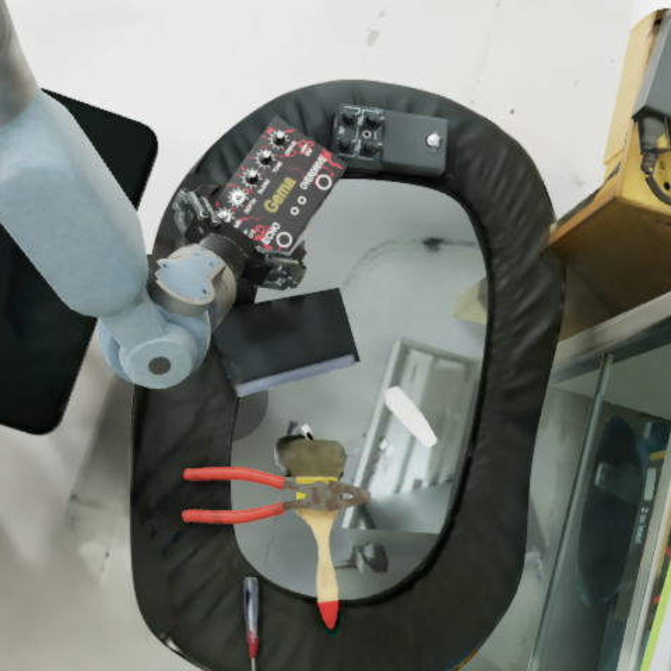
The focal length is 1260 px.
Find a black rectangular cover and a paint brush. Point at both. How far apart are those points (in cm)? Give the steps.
Black rectangular cover: pixel (283, 341), depth ≈ 134.3 cm
Paint brush: pixel (302, 457), depth ≈ 133.0 cm
Difference across the image ≈ 12.4 cm
Depth difference = 134.3 − 133.0 = 1.3 cm
Distance = √(difference across the image² + depth difference²) = √(12.4² + 1.3²) = 12.5 cm
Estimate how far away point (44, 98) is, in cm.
91.1
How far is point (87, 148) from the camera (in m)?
0.96
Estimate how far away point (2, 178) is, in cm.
89.5
